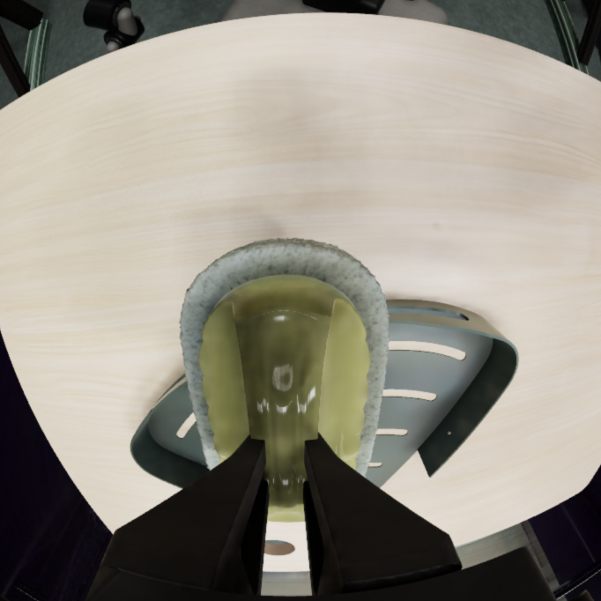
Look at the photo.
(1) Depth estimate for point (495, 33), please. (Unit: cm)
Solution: 59.1 cm
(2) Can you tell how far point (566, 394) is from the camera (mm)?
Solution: 233 mm
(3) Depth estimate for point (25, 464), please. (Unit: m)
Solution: 0.729 m
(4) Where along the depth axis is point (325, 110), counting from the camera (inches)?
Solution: 6.3 in
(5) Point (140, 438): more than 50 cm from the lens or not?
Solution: no
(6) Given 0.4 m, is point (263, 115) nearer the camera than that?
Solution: yes
